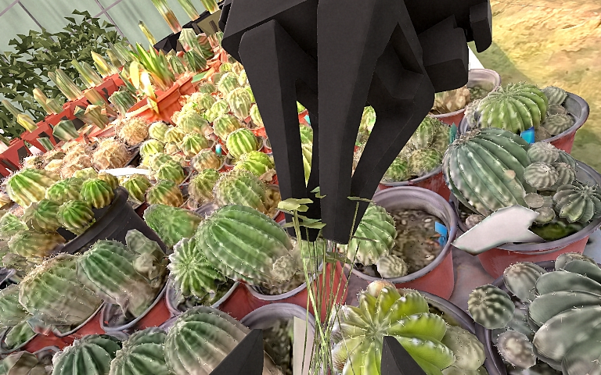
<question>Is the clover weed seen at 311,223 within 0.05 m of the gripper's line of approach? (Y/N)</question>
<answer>Y</answer>
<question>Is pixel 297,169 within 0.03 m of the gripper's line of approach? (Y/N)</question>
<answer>N</answer>
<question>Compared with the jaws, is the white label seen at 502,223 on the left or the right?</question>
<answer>Pretty sure it's right.</answer>
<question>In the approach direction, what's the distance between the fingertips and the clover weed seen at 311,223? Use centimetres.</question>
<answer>The clover weed seen at 311,223 is 1.9 cm ahead.</answer>
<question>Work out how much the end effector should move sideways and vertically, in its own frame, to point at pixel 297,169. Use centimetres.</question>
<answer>The alignment correction needed for pixel 297,169 in the gripper's frame is 1.0 cm to the left and 4.9 cm up.</answer>
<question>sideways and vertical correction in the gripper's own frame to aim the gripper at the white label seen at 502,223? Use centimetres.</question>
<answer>It's 13.3 cm to the right and 2.4 cm down.</answer>
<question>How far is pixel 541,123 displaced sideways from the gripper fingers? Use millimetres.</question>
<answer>Around 225 mm to the right.</answer>
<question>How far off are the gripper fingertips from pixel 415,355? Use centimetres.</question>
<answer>The fingertips are 11.2 cm from pixel 415,355.</answer>
